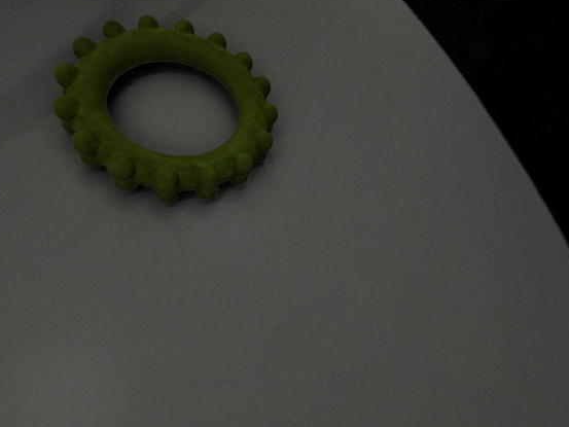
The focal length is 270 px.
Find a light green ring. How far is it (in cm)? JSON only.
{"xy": [98, 150], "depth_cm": 7.2}
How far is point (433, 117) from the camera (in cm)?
12.8
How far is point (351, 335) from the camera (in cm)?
8.2
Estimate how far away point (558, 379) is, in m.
0.095
